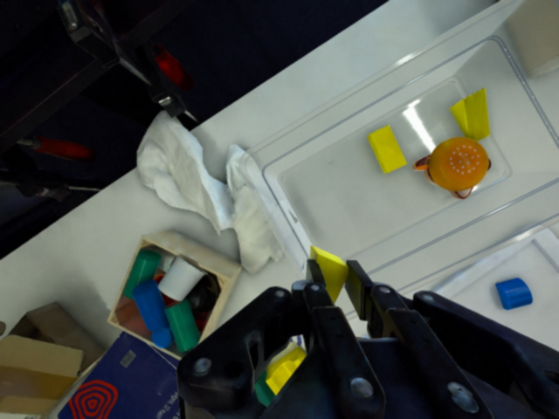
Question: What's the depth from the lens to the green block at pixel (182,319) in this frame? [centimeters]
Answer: 29.7 centimeters, roughly.

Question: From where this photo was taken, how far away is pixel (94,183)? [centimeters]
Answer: Close to 36.7 centimeters.

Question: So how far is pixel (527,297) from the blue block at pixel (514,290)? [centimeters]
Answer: Best guess: 1.8 centimeters.

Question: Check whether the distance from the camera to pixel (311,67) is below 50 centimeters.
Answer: yes

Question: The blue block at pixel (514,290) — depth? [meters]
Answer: 0.303 meters or so.

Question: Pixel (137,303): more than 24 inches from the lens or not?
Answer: no

